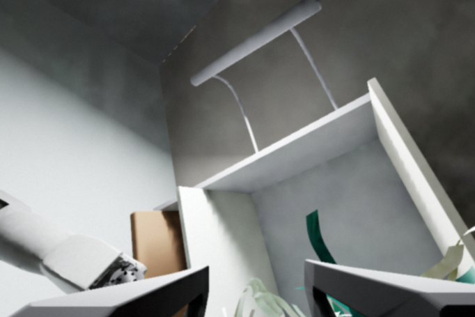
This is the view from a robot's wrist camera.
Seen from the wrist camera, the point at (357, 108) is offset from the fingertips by 22.0 centimeters right.
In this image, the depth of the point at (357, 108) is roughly 44.7 centimeters.
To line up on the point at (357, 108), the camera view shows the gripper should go up.
